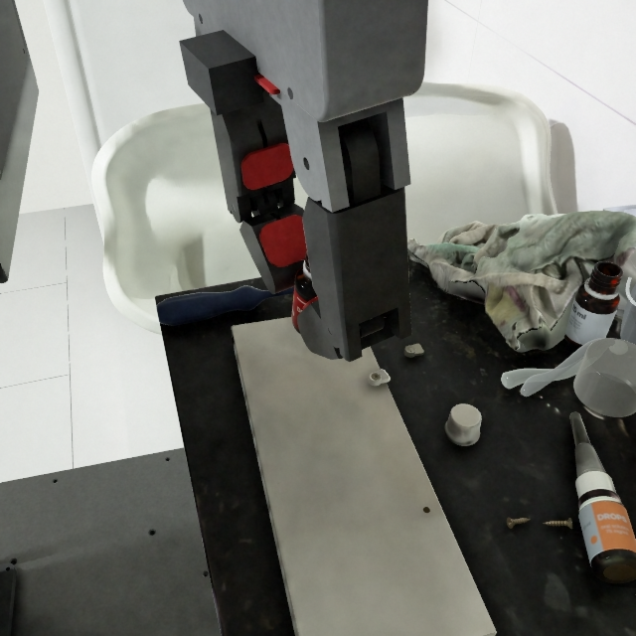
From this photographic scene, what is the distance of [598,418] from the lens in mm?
458

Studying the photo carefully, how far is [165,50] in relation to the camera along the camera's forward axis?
1.584m

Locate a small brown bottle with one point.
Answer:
[583,322]

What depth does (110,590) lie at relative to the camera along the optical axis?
1.002m

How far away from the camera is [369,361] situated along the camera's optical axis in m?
0.472

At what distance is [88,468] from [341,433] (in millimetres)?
886

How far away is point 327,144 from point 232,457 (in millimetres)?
238

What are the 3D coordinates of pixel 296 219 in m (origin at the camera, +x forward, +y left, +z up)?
(0.425, 0.014, 0.065)

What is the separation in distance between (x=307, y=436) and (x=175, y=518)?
2.510 ft

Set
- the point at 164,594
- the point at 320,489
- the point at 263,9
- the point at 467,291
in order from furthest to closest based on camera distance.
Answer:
the point at 164,594, the point at 467,291, the point at 320,489, the point at 263,9

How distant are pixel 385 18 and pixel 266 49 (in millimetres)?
64

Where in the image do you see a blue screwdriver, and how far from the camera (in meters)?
[184, 314], 0.513 meters

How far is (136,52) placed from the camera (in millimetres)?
1567

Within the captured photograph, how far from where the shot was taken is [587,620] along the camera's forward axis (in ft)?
1.153

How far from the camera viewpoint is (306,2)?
22.7cm

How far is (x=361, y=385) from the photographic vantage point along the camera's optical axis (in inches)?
17.89

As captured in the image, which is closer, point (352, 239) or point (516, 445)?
point (352, 239)

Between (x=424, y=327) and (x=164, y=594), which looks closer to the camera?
(x=424, y=327)

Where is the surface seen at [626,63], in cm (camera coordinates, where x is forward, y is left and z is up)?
(82.3, -39.3, 32.5)

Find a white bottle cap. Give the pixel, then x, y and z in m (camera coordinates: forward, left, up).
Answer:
(470, 423), at (0.428, -0.101, -0.070)
